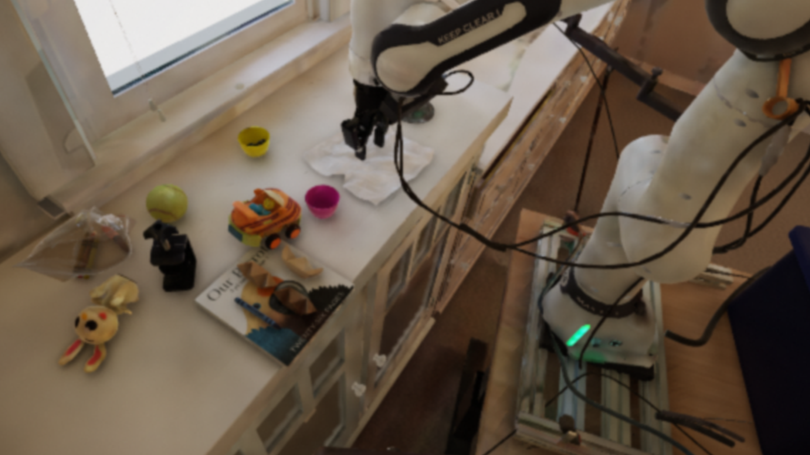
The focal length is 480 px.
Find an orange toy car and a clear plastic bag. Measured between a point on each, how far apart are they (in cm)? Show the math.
Orange toy car: at (284, 209), depth ~ 77.6 cm
Clear plastic bag: at (107, 243), depth ~ 71.5 cm
Difference across the image ~ 25.6 cm
Depth difference = 77.6 - 71.5 = 6.1 cm
Straight-line distance = sqrt(difference across the image**2 + depth difference**2) = sqrt(25.6**2 + 6.1**2) = 26.3 cm
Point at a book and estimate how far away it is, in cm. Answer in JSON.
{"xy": [277, 345], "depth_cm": 68.0}
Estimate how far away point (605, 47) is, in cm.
107.0
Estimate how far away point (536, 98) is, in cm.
150.2
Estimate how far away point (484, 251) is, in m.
2.187
